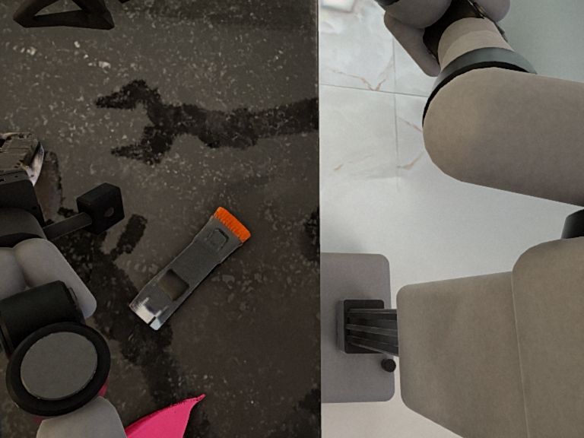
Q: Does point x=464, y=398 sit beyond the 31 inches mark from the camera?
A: no
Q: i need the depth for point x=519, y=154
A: 10.4 inches
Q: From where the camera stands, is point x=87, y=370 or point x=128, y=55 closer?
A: point x=87, y=370
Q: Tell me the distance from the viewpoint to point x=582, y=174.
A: 10.2 inches
